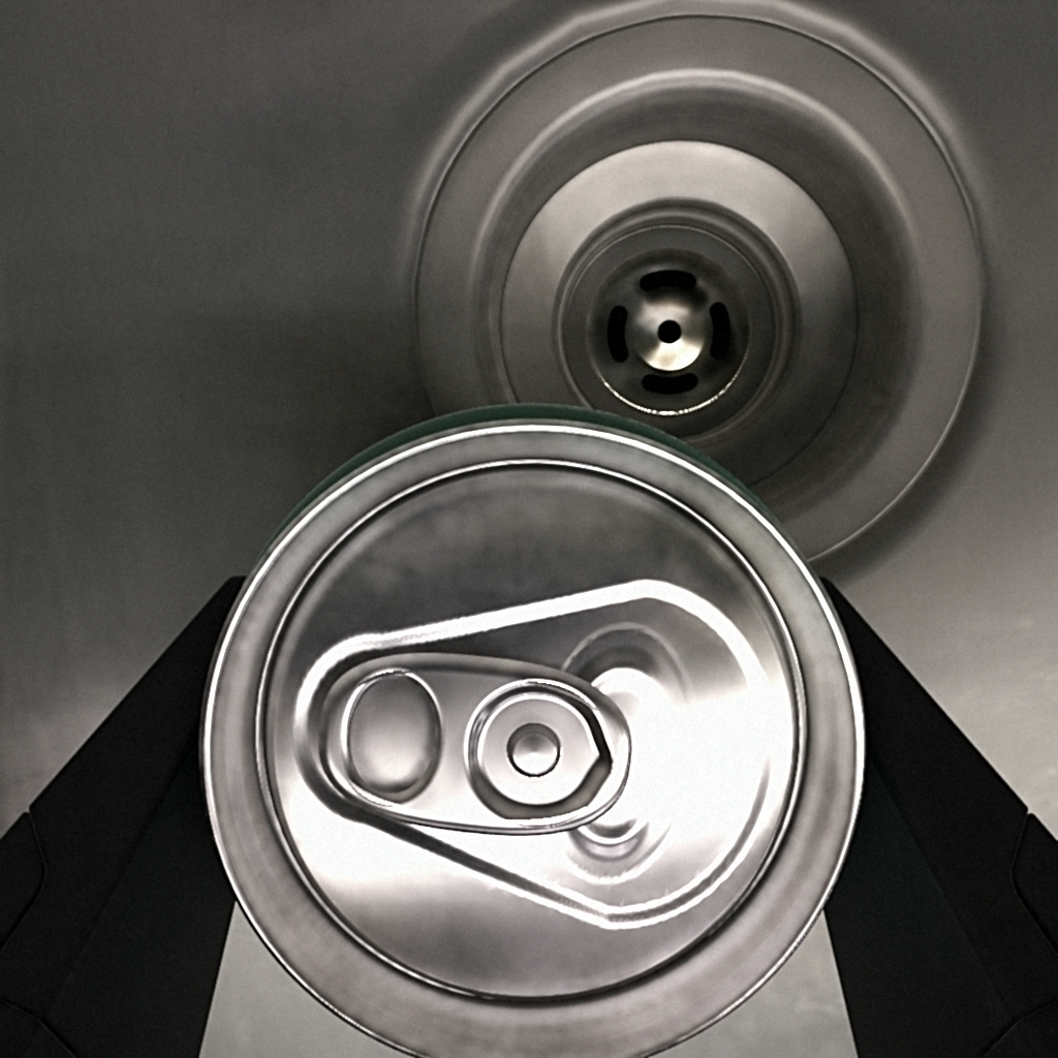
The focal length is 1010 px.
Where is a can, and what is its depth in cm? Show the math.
Location: (639, 799)
Edge pixels: (199, 730), (865, 730)
Apparent span = 865 - 199 = 666 px
True span ≈ 5.4 cm
Depth = focal length * true span / apparent span = 1010 * 5.4 / 666 = 8.2 cm
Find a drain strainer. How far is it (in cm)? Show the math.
Location: (666, 300)
Edge pixels: (668, 247), (668, 416)
Apparent span = 416 - 247 = 169 px
True span ≈ 4.1 cm
Depth = focal length * true span / apparent span = 1010 * 4.1 / 169 = 24.5 cm
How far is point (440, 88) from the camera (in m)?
0.20
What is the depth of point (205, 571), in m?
0.20
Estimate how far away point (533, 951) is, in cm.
8.5
